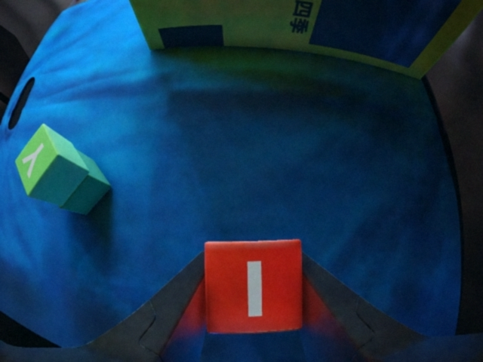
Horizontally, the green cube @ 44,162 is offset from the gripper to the left.
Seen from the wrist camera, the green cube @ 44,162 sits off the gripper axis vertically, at 0.039 m up.
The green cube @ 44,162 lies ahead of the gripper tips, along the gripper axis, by 0.013 m.
